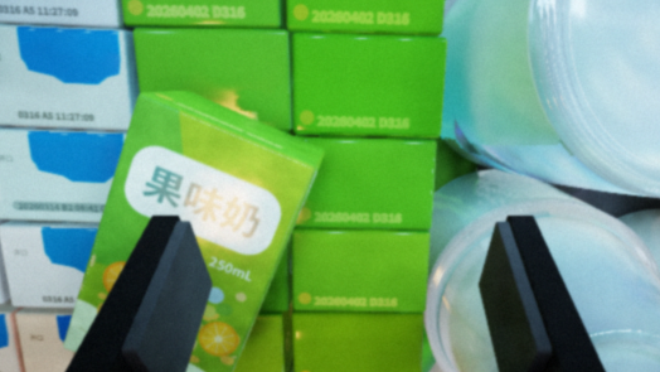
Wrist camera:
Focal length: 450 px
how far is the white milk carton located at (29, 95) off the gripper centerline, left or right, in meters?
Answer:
left 0.137 m
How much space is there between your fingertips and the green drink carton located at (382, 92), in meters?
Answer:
approx. 0.092 m
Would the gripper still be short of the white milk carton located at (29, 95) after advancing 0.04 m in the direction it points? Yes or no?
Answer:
yes
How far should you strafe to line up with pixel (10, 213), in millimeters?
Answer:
left 156 mm
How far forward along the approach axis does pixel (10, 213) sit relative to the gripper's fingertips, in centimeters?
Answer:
approx. 6.6 cm
